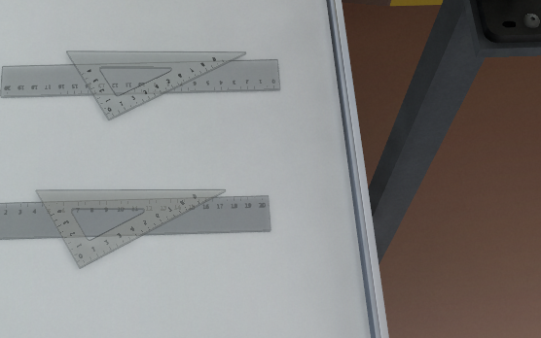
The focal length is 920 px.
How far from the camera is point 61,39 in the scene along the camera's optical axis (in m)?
0.707

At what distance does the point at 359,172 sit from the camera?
0.678 m

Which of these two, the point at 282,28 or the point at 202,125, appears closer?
the point at 202,125

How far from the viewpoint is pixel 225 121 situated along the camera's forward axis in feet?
2.246

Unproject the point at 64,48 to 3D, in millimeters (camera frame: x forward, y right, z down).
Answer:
(703, -158, -93)

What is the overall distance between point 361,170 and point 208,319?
0.165 meters

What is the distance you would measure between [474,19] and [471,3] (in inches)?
0.62

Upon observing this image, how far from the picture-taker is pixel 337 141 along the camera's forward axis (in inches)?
26.94

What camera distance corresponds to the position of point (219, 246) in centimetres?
63.9

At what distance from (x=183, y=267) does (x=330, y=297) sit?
0.103m

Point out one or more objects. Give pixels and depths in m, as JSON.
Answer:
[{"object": "clear ruler", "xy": [195, 219], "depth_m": 0.644}]

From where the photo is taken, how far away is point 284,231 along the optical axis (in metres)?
0.648

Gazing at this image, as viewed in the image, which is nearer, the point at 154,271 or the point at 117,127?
the point at 154,271

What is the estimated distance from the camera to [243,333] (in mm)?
612

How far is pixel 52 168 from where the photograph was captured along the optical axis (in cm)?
65.6

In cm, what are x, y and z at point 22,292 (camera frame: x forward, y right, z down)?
(61.2, -16.7, 8.4)

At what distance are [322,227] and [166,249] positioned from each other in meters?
0.111

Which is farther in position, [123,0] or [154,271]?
[123,0]
